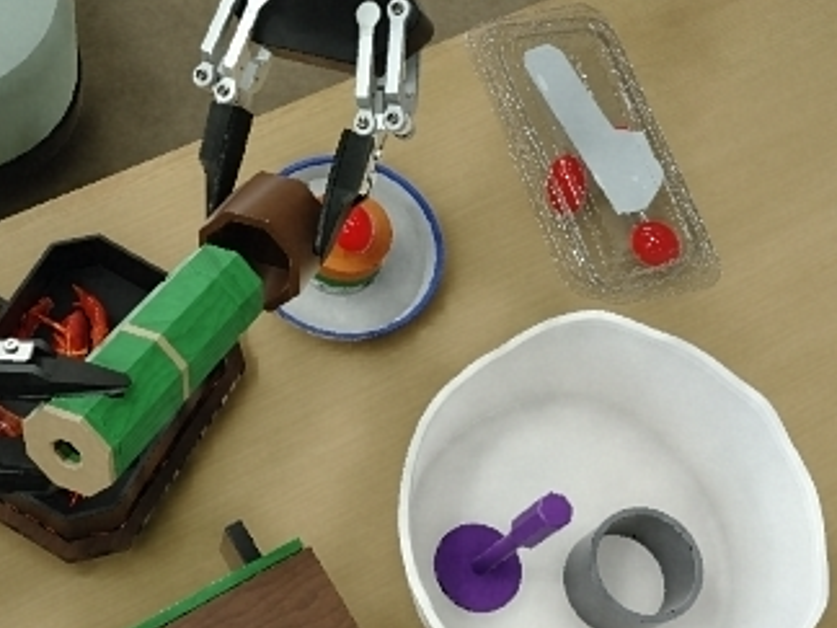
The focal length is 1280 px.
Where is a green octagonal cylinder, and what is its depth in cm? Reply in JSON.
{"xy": [153, 337], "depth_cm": 50.0}
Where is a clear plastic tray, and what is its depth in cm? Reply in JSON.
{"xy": [590, 153], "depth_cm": 80.5}
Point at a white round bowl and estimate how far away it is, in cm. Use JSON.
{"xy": [750, 512], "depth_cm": 74.0}
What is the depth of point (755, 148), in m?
0.88
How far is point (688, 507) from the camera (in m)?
0.78
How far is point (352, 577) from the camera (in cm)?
74.3
